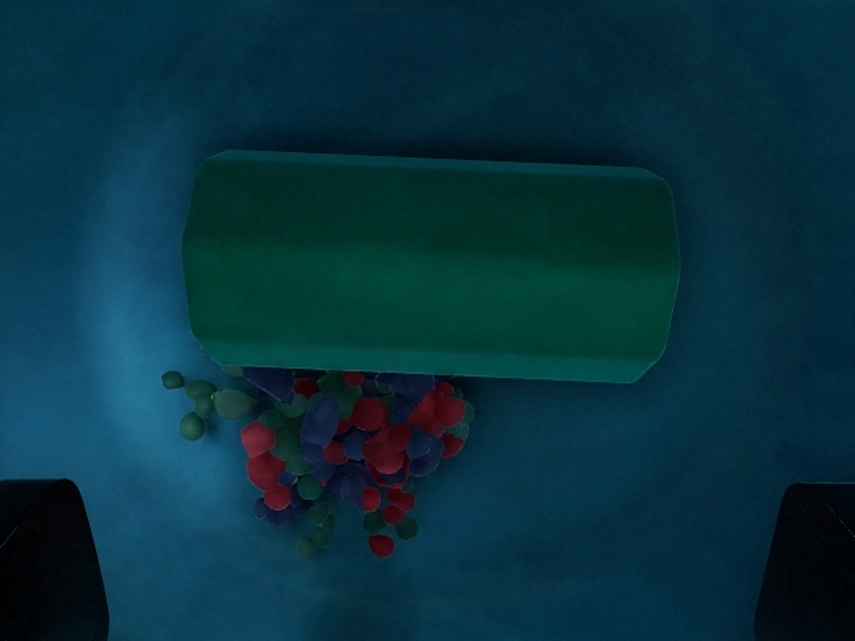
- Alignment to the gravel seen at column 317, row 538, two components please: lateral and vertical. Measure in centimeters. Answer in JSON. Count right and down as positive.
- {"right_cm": -2.1, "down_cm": 3.8}
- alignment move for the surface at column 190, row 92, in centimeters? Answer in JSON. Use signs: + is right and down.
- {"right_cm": -3.5, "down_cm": -4.3}
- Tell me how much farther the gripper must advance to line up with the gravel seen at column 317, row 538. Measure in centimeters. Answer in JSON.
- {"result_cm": 4.1}
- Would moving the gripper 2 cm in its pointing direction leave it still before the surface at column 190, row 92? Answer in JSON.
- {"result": true}
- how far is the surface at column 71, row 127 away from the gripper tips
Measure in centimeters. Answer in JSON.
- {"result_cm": 7.1}
